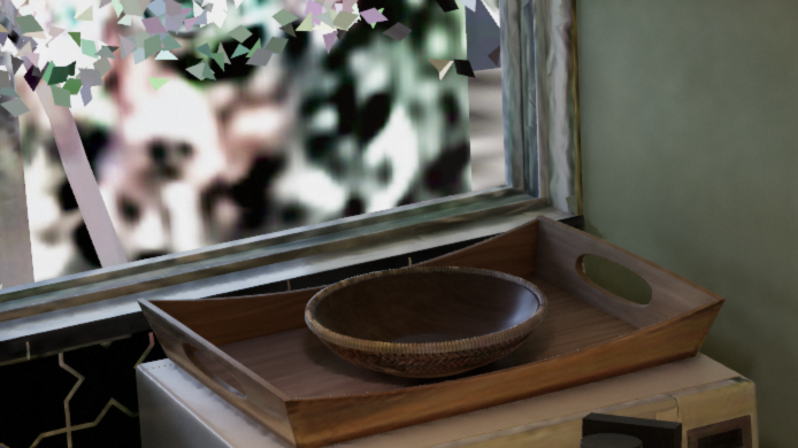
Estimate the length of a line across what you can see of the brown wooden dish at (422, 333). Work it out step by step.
Real size ≈ 23.8 cm
Edges: (305, 322), (540, 322)
Apparent size = 540 − 305 = 235 px
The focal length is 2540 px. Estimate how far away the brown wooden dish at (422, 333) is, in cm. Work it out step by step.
Depth = focal length × real size ÷ apparent size = 2540 × 23.8 ÷ 235 = 257.2 cm
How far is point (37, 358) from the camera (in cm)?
272.6
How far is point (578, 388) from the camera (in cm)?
255.8
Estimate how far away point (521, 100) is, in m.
3.084
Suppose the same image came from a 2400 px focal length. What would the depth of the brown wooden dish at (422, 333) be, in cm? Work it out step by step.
Depth = focal length × real size ÷ apparent size = 2400 × 23.8 ÷ 235 = 243.1 cm
